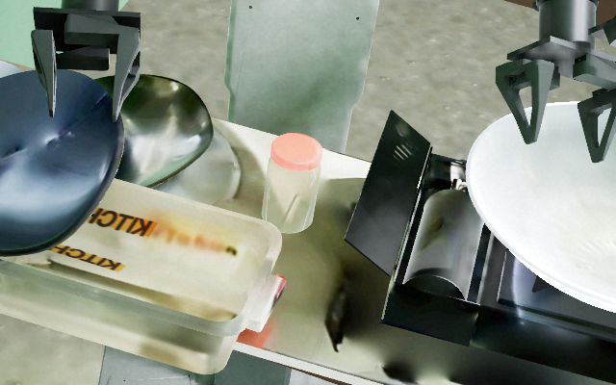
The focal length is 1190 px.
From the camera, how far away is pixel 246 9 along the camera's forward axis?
58.67 inches

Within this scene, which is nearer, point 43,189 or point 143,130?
point 43,189

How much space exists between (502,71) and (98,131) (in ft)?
1.366

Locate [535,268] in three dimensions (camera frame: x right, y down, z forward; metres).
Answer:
(0.205, 0.068, 1.069)

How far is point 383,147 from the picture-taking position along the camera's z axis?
1298mm

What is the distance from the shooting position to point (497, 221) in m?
1.168

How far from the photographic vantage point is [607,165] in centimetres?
129.3

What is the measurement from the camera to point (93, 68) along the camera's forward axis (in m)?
1.191

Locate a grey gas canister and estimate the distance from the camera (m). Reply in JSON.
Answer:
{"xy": [431, 255], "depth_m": 1.193}

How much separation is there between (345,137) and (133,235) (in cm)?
45.9

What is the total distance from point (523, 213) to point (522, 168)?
56mm

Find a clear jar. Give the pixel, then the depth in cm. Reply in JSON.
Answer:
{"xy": [284, 184], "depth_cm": 127.0}

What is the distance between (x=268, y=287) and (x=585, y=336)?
31.3 cm

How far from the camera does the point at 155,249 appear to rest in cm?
124.1

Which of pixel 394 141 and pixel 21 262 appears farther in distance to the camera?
pixel 394 141

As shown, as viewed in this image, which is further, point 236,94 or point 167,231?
point 236,94

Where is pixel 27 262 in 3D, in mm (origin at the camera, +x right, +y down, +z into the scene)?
(-289, 72, 1226)

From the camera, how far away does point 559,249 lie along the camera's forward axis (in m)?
1.217

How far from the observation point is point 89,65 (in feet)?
3.891
